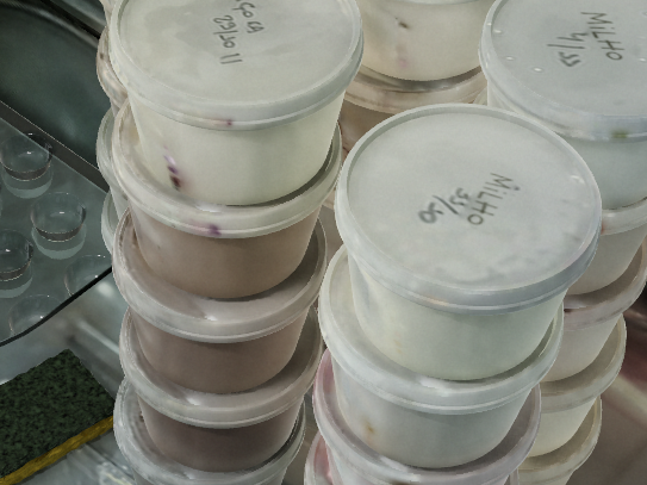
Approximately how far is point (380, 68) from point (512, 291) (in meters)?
0.230

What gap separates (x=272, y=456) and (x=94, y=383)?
15.6cm

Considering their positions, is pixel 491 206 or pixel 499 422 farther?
pixel 499 422

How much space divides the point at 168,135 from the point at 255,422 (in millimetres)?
213

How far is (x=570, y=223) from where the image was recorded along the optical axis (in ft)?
2.398

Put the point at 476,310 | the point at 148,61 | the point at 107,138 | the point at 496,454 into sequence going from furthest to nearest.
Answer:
the point at 107,138, the point at 496,454, the point at 148,61, the point at 476,310

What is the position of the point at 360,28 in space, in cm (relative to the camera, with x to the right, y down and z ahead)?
(1.8, -10.3, 79.7)

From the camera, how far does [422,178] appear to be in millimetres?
744

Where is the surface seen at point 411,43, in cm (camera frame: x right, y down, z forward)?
(4.6, -10.4, 87.0)

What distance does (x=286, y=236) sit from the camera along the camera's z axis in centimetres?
84.9

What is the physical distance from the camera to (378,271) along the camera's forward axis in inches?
28.02

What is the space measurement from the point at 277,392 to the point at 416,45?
213 mm

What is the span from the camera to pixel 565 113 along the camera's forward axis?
784 millimetres

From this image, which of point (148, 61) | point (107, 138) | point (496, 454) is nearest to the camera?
point (148, 61)

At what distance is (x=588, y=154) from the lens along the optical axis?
804 mm

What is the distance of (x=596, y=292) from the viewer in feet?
2.973

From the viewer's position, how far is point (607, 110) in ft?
2.591

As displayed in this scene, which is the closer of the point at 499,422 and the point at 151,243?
the point at 499,422

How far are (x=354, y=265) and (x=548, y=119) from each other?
125mm

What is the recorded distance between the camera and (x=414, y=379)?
2.501 feet

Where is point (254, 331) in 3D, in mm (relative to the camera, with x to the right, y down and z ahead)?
(-36, 47, 879)

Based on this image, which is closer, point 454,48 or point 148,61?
point 148,61

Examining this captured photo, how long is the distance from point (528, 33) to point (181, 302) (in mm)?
229
